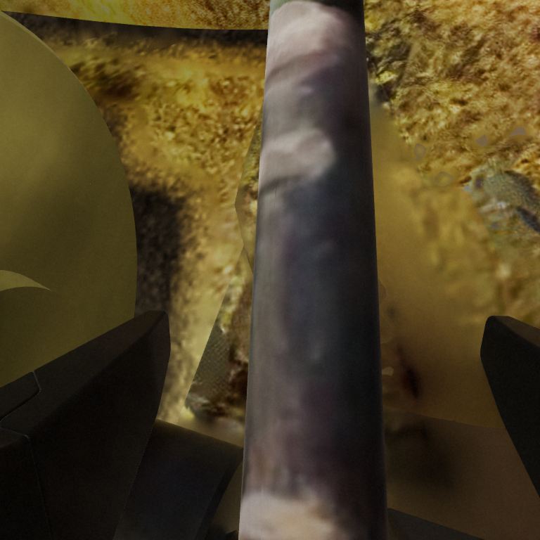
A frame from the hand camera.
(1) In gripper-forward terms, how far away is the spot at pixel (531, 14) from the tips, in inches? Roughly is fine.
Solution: 9
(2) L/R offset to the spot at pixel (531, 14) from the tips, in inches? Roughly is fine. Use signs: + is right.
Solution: 5
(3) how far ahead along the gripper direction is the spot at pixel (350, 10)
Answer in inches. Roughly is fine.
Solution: 4
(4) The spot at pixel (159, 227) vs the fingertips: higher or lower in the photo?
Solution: higher
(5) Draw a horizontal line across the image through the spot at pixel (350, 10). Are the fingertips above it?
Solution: no
